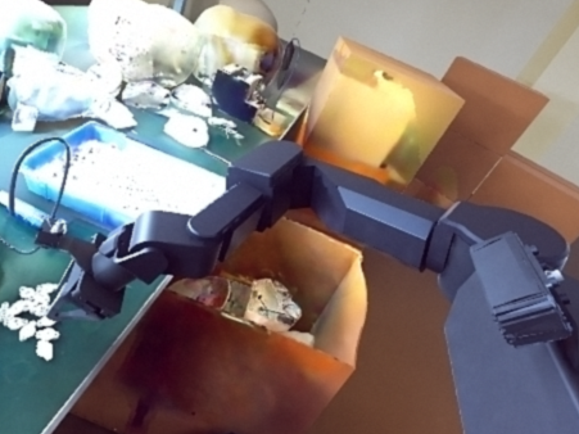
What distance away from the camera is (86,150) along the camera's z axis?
2.666 feet

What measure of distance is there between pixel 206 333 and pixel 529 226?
26.85 inches

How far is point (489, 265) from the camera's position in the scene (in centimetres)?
30.9

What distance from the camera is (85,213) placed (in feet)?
2.27

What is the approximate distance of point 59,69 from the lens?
829 millimetres

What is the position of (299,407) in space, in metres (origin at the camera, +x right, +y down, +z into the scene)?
(0.014, 0.459, 1.004)

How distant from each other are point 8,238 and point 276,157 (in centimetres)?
46.6

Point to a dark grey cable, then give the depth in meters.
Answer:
(18,163), 0.319 meters

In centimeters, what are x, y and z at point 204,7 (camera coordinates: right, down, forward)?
(-46.5, -114.0, 183.0)

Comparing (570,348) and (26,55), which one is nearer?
(570,348)

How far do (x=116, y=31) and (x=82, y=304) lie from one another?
87.1cm

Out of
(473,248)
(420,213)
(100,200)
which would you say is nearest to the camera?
(473,248)

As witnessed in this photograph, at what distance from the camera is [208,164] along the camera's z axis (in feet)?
3.33

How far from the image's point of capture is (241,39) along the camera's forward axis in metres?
1.31

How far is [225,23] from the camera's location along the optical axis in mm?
1323

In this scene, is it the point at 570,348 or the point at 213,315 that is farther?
the point at 213,315

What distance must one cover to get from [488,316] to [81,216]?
0.67 m

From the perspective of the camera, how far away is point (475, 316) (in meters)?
0.42
